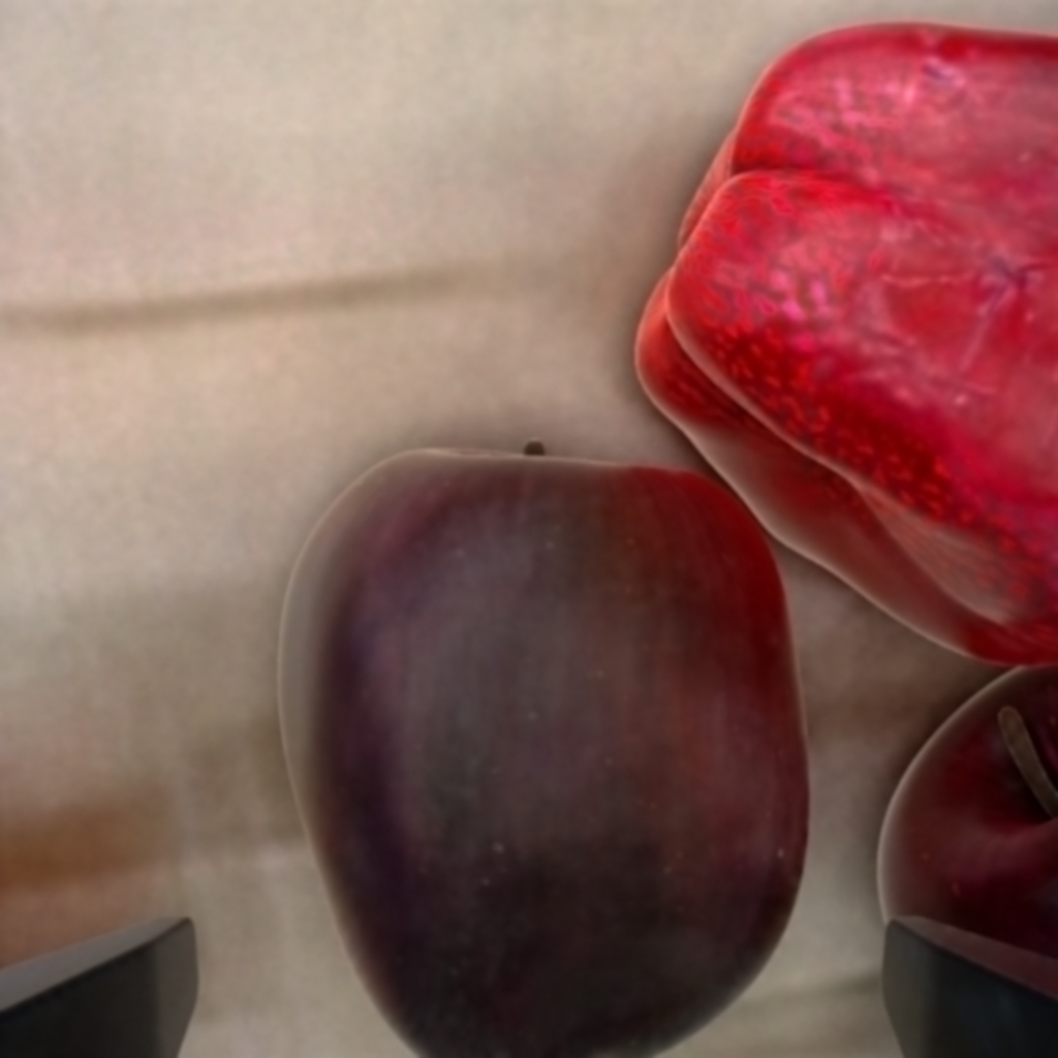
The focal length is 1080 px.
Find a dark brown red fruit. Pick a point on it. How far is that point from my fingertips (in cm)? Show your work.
Where the fingertips would meet: at (541, 938), depth ≈ 12.8 cm
Dark brown red fruit: at (589, 866), depth ≈ 10.4 cm
Ahead = object depth - fingertip depth = 10.4 - 12.8 = -2.4 cm
Right of the fingertips ≈ 0.4 cm
Down from the fingertips ≈ -1.6 cm
Total distance = √(ahead² + right² + down²) = √((-2.4)² + 0.4² + (-1.6)²) = 2.9 cm
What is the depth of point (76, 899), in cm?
16.8
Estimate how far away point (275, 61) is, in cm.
15.0
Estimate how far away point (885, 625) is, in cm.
17.8
